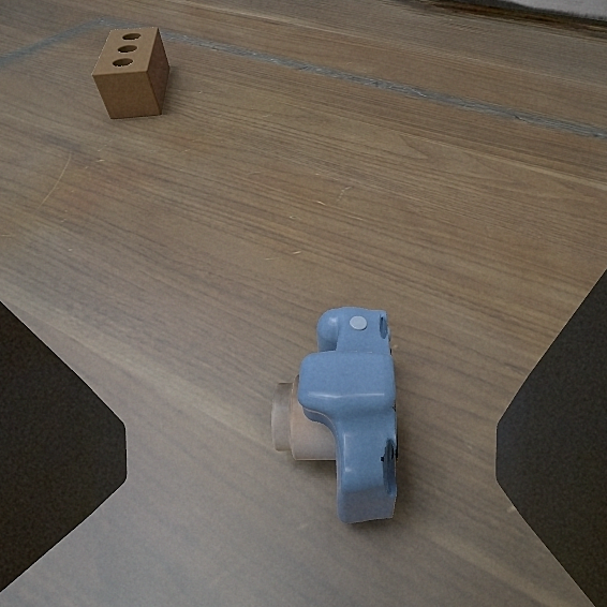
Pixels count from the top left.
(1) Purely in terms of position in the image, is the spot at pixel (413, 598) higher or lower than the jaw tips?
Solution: lower
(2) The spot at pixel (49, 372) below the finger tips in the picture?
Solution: no
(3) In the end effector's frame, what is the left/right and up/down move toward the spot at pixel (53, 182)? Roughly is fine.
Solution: left: 22cm and up: 10cm
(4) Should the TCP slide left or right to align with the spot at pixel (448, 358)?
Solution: right
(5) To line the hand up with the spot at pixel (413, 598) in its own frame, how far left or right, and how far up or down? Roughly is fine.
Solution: right: 3cm and down: 9cm
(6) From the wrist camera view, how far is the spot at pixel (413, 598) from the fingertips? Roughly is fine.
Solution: 12cm
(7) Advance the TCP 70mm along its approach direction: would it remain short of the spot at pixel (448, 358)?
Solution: yes
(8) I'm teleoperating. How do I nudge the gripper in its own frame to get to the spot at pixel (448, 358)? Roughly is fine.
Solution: right: 6cm, down: 1cm and forward: 15cm
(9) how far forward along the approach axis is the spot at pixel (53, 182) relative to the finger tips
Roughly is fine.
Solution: 26cm
